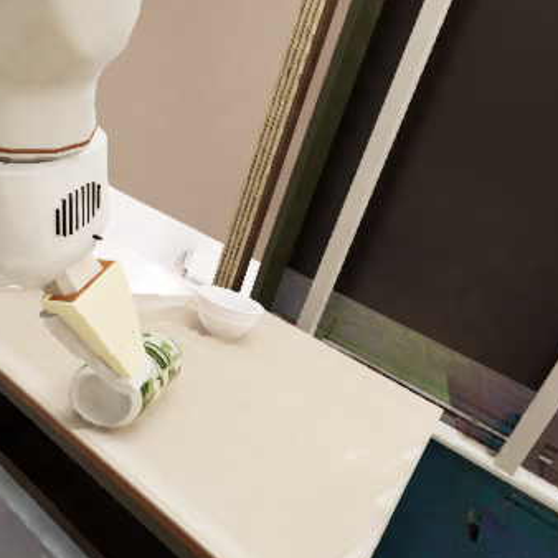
the surface at (446, 527) camera depth - 69cm.
the white bowl at (218, 312) observed depth - 64cm.
nearer item, the surface at (316, 243) vs the surface at (293, 486) - The surface at (293, 486).
distance between the white bowl at (218, 312) and the surface at (316, 243) - 51cm.
the surface at (2, 177) camera depth - 17cm.
far object the surface at (180, 509) vs the surface at (525, 297) - The surface at (525, 297).
the surface at (0, 364) distance from lens - 40cm.
